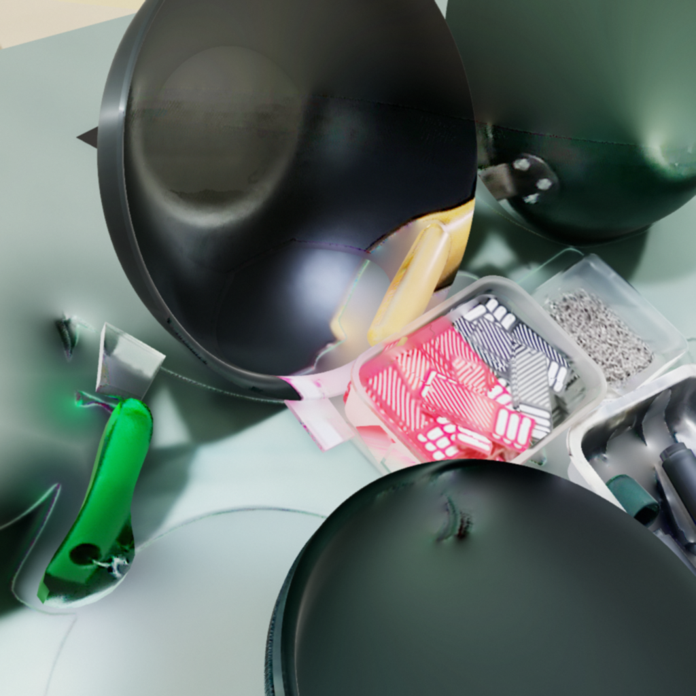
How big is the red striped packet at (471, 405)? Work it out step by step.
True span ≈ 8.0 cm
Edge pixels: (429, 387), (530, 432)
Span in the image = √((530 − 429)² + (432 − 387)²) = 111 px
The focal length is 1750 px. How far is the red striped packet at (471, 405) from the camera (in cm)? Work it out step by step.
Distance = focal length × true span ÷ span in the image = 1750 × 8.0 ÷ 111 = 126.1 cm
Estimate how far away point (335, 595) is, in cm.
110.6
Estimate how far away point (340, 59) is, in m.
1.337
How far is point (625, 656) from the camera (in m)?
1.168
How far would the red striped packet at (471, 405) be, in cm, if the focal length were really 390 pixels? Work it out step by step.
Distance = focal length × true span ÷ span in the image = 390 × 8.0 ÷ 111 = 28.1 cm
